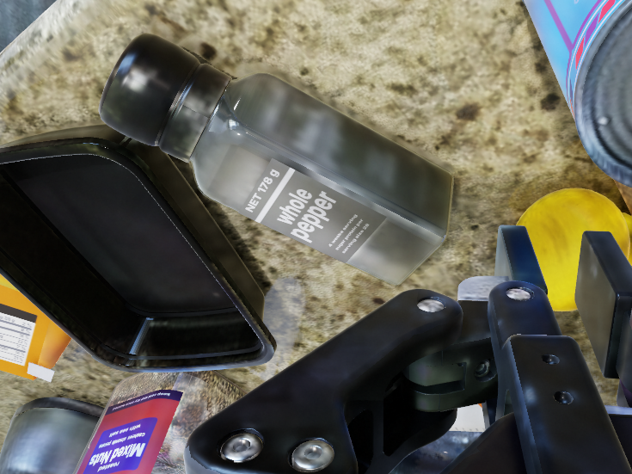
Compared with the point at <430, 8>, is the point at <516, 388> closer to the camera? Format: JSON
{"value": true}
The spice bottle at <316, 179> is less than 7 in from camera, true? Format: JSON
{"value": false}
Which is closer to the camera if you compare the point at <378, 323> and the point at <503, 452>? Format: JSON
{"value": "point at <503, 452>"}
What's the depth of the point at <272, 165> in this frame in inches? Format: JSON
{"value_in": 11.9}
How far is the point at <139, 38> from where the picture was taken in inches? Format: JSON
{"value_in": 11.9}
